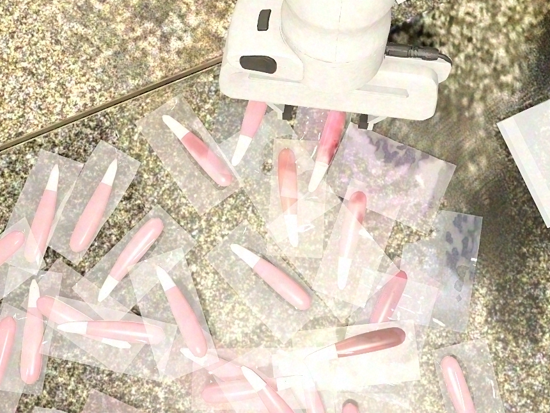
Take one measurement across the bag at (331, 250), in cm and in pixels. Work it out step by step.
Actual span ≈ 11.6 cm
Edges: (294, 205), (370, 296)
Span in pixels = √((370 − 294)² + (296 − 205)²) = 119 px
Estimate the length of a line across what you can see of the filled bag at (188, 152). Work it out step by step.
Actual span ≈ 11.7 cm
Edges: (158, 108), (222, 200)
Span in pixels = √((222 − 158)² + (200 − 108)²) = 112 px
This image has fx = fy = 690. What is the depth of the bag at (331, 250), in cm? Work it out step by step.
Depth = focal length × actual span / span in pixels = 690 × 11.6 / 119 = 67.3 cm
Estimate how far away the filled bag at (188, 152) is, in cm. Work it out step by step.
Depth = focal length × actual span / span in pixels = 690 × 11.7 / 112 = 72.1 cm
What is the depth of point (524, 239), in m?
0.711
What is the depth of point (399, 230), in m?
0.710
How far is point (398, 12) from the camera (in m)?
0.742
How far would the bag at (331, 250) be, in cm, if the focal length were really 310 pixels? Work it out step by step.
Depth = focal length × actual span / span in pixels = 310 × 11.6 / 119 = 30.2 cm
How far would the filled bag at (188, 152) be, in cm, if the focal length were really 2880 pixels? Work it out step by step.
Depth = focal length × actual span / span in pixels = 2880 × 11.7 / 112 = 300.9 cm
